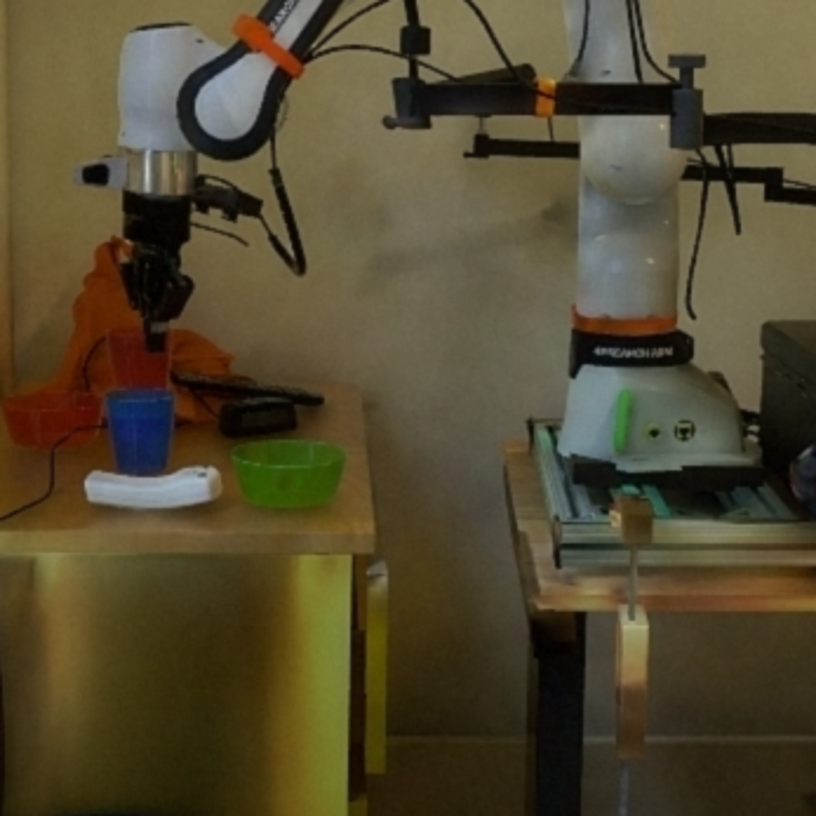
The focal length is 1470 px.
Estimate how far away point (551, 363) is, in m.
2.262
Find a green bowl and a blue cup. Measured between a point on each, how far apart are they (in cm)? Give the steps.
Green bowl: at (273, 483), depth: about 144.8 cm
Blue cup: at (139, 412), depth: about 155.7 cm
Offset in the image plane: about 17.1 cm
Depth offset = 155.7 - 144.8 = 10.9 cm
Straight-line distance = sqrt(offset in the image plane^2 + depth offset^2) = sqrt(17.1^2 + 10.9^2) = 20.3 cm
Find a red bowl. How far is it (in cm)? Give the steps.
Location: (50, 422)
Edge pixels: (4, 423), (103, 415)
Size in pixels = sqrt((103 - 4)^2 + (423 - 415)^2) = 99 px
Real size: about 11.0 cm
Distance from the camera = focal length * real size / size in pixels = 1470 * 11.0 / 99 = 163.3 cm
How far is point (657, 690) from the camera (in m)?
2.382
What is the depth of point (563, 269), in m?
2.235
